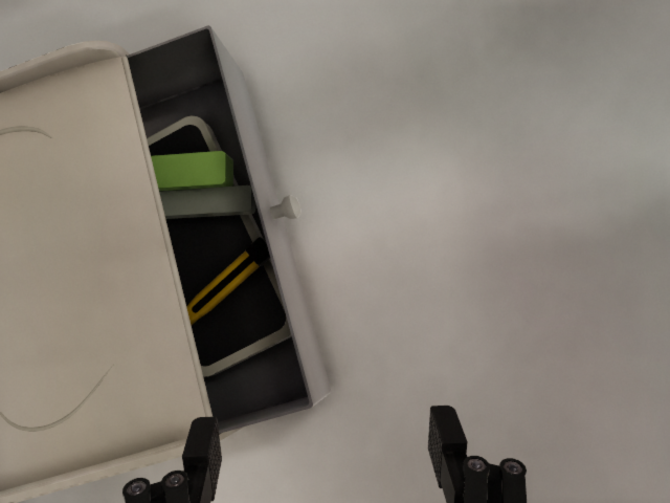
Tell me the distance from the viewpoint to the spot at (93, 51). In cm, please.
Roughly 31.4cm.
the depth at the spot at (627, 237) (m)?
0.329m or so.
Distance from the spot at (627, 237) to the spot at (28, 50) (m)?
It comes to 0.442m.
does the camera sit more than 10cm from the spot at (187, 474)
yes
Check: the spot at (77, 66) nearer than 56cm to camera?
yes
